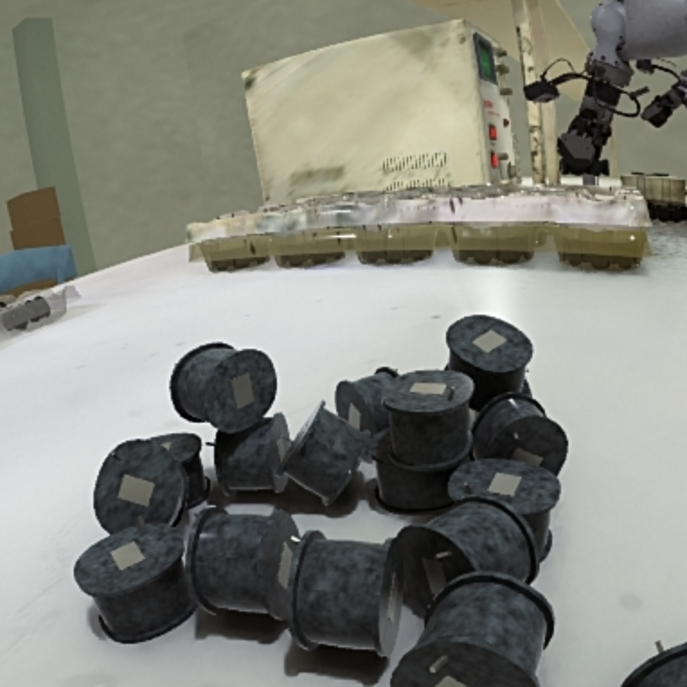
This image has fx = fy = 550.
How far apart, point to point, are the plastic tray at pixel column 526, row 209 and the spot at pixel column 342, row 62 in mm? Return JSON.
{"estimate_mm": 745}
Report the depth value at the spot at pixel column 535, row 678. (in mm) Return JSON.
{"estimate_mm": 81}
Camera-to-plastic tray at pixel column 526, row 209 range in mm? Return JSON.
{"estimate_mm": 521}
